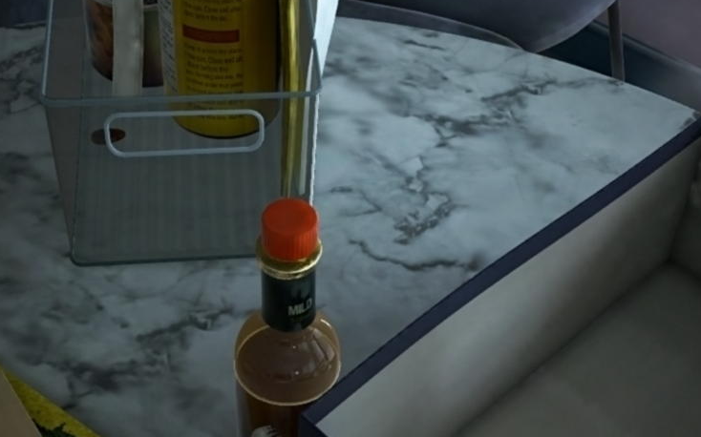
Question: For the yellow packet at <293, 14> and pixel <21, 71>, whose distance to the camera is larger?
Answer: pixel <21, 71>

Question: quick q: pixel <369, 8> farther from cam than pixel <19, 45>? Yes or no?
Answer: yes

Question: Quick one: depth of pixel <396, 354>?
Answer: approximately 58.3 cm

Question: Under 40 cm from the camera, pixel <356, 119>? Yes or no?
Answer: no

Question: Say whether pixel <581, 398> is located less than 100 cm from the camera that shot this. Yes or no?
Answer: yes

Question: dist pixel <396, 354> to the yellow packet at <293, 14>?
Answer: approximately 20.7 cm

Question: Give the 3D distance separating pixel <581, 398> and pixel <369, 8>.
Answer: approximately 82.5 cm

